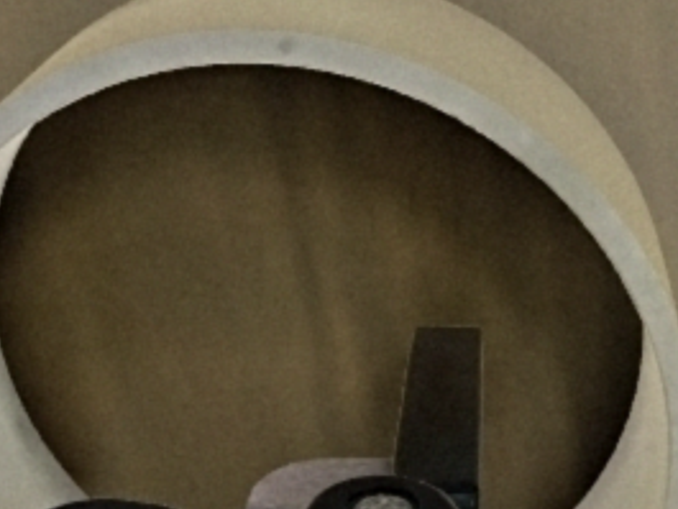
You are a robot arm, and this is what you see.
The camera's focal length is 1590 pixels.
Camera-to-pixel (622, 474) range? [inches] Number only. 7
Depth reading at pixel (520, 489)? [inches] Number only. 7
How far would I have to move to get from pixel (116, 326) to pixel (520, 489) in a straight line? [inches] Number only. 2
I'd like to know the distance between pixel (635, 384) and pixel (49, 400). [inches] Number only. 3
In the actual world, pixel (16, 190) is how far from pixel (622, 474)? [inches] Number only. 3
What distance separates pixel (116, 326) from the camera? [inches] Number only. 7
